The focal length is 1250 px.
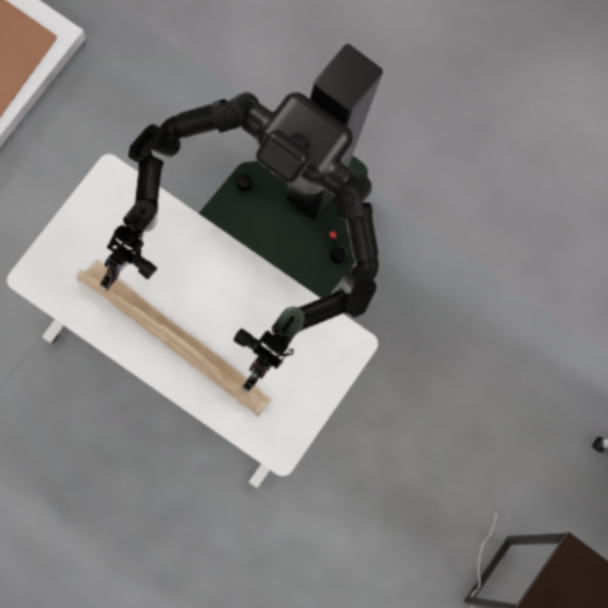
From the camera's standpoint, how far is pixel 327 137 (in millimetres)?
3943

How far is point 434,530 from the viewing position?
507.1 cm

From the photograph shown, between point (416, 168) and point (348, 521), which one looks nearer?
point (348, 521)

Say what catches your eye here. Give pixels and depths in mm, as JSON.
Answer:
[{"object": "tan towel", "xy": [188, 349], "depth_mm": 4256}]

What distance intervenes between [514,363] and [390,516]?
2.737ft

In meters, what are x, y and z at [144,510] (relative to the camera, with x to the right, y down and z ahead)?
(-0.638, 0.824, 4.982)

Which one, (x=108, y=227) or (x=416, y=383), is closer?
(x=108, y=227)

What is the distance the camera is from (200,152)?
5334 mm

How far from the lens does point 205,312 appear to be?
4.371 metres

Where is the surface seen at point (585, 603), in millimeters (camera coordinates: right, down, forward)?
(939, 997, 4146)

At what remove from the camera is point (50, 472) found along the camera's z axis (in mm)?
4981

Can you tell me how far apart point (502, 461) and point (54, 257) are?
2.035 meters

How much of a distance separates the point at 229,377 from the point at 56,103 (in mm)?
1728

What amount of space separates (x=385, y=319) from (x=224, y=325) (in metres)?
1.078

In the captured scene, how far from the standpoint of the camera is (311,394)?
4.338 m

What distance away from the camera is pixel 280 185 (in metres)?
5.003

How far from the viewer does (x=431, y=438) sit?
16.909 ft
